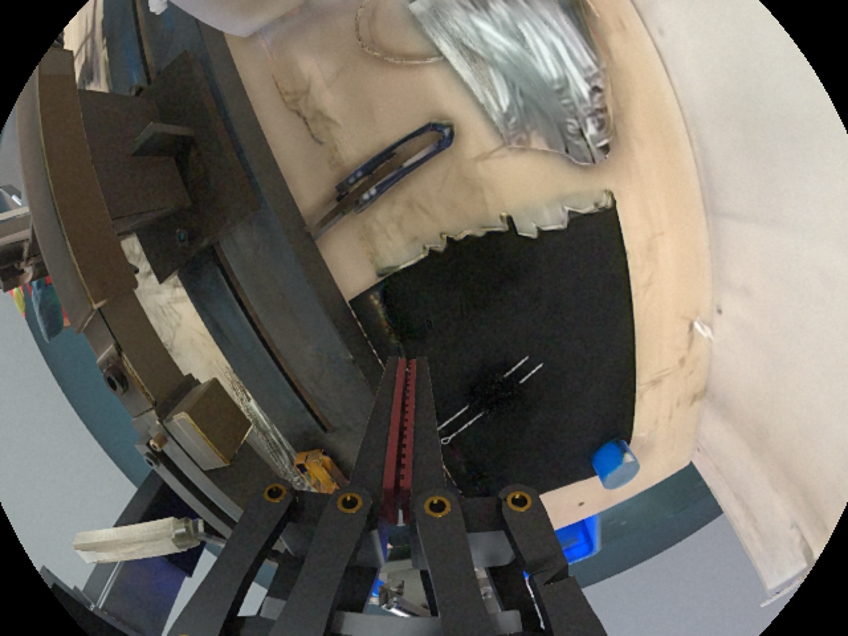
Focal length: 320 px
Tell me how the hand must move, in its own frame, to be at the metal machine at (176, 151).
Left by 15.0 centimeters, up by 12.5 centimeters, forward by 5.0 centimeters
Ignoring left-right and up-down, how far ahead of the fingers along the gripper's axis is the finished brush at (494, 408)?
9.5 centimeters
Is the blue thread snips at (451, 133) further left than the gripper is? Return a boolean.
False
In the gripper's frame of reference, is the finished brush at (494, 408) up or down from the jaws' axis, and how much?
Down by 9.5 centimeters
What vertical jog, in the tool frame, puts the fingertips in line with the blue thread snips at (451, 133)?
Up by 12.2 centimeters
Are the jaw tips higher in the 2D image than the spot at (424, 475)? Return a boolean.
True
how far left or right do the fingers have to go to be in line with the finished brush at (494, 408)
Right by 6.9 centimeters
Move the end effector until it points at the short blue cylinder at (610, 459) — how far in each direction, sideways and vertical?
Right by 21.3 centimeters, down by 17.4 centimeters
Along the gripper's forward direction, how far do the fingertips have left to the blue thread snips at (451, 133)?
10.0 centimeters
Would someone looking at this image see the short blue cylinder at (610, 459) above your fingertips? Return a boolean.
False
